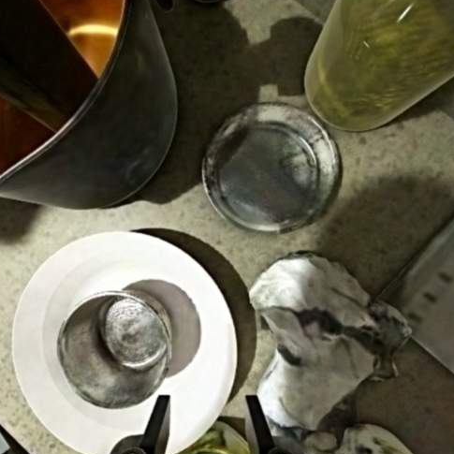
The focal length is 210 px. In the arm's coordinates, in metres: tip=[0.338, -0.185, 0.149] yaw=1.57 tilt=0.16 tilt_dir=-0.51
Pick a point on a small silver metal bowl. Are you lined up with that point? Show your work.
Small silver metal bowl: pixel (109, 353)
Where the gripper would land: (215, 334)
Gap right in the image ≈ -0.124 m
Gap up in the image ≈ -0.034 m
Image right, in the arm's axes = (cos(yaw), sin(yaw)) = (cos(1.57), sin(1.57)) = (0.001, 1.000)
Image up, in the arm's axes = (-sin(yaw), cos(yaw)) = (-1.000, 0.001)
Move = gap right * image right + gap up * image up = -0.124 * (0.001, 1.000) + (-0.034) * (-1.000, 0.001) = (0.034, -0.124) m
New position = tip + move = (0.338, -0.185) + (0.034, -0.124) = (0.372, -0.309) m
Distance to move = sqrt(0.034^2 + (-0.124)^2) = 0.129 m
Lined up (within 0.02 m)? 0.129 >= 0.02, so no
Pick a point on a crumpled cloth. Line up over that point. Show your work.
Crumpled cloth: pixel (305, 380)
Where the gripper would land: (215, 334)
Gap right in the image ≈ 0.077 m
Gap up in the image ≈ -0.019 m
Image right, in the arm's axes = (cos(yaw), sin(yaw)) = (cos(1.57), sin(1.57)) = (0.001, 1.000)
Image up, in the arm's axes = (-sin(yaw), cos(yaw)) = (-1.000, 0.001)
Move = gap right * image right + gap up * image up = 0.077 * (0.001, 1.000) + (-0.019) * (-1.000, 0.001) = (0.019, 0.077) m
New position = tip + move = (0.338, -0.185) + (0.019, 0.077) = (0.357, -0.108) m
Distance to move = sqrt(0.019^2 + 0.077^2) = 0.079 m
Lined up already (within 0.02 m)? 0.079 >= 0.02, so no
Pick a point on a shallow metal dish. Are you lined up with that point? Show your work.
Shallow metal dish: pixel (267, 145)
Where the gripper would land: (215, 334)
Gap right in the image ≈ 0.056 m
Gap up in the image ≈ 0.200 m
Image right, in the arm's axes = (cos(yaw), sin(yaw)) = (cos(1.57), sin(1.57)) = (0.001, 1.000)
Image up, in the arm's axes = (-sin(yaw), cos(yaw)) = (-1.000, 0.001)
Move = gap right * image right + gap up * image up = 0.056 * (0.001, 1.000) + 0.200 * (-1.000, 0.001) = (-0.200, 0.056) m
New position = tip + move = (0.338, -0.185) + (-0.200, 0.056) = (0.138, -0.129) m
Distance to move = sqrt((-0.200)^2 + 0.056^2) = 0.208 m
Lined up (within 0.02 m)? 0.208 >= 0.02, so no
